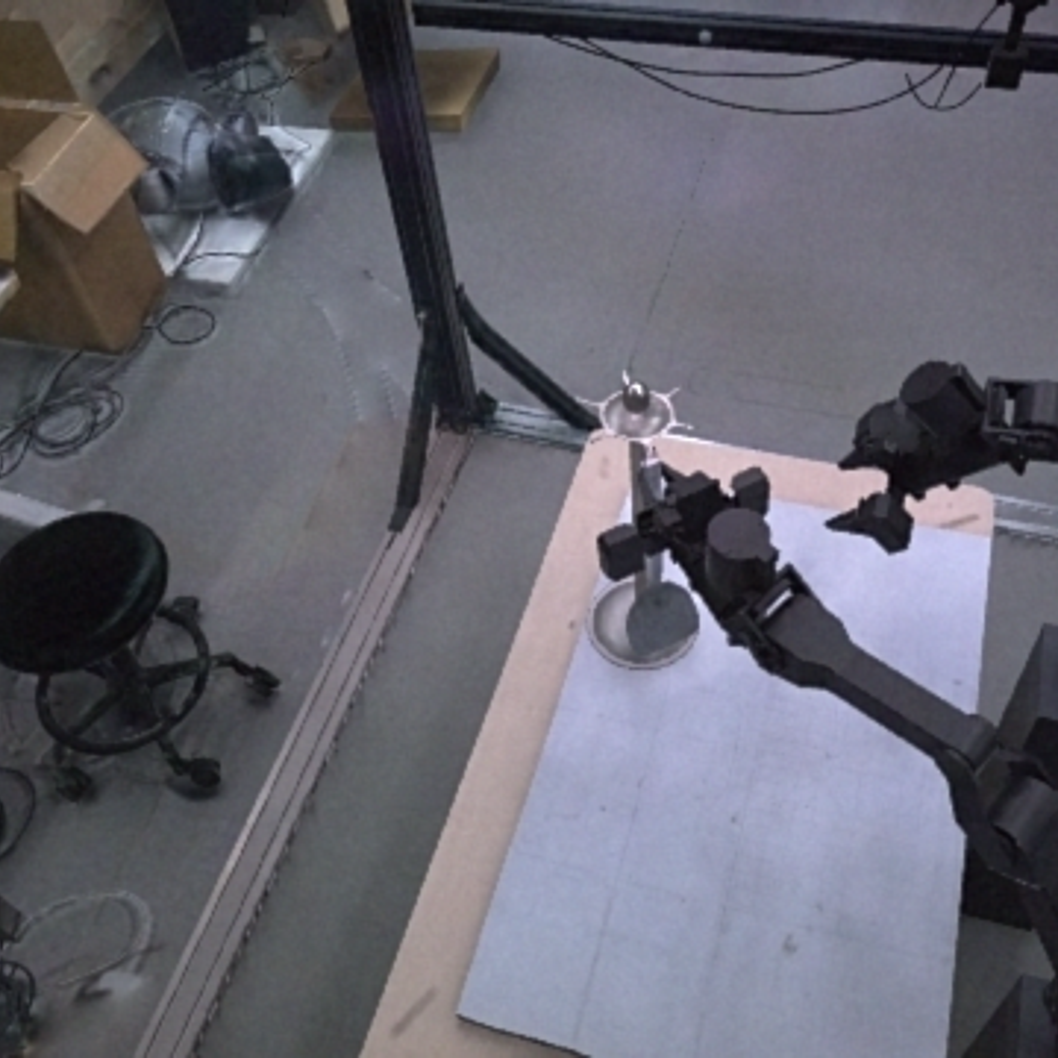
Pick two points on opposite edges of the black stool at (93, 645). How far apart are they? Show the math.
Real size ≈ 56.4 cm
Edge pixels: (12, 548), (211, 787)
Apparent size = √((211 - 12)² + (787 - 548)²) = 311 px
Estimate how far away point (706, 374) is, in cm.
274.7
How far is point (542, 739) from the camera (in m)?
1.487
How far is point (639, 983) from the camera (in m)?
1.271
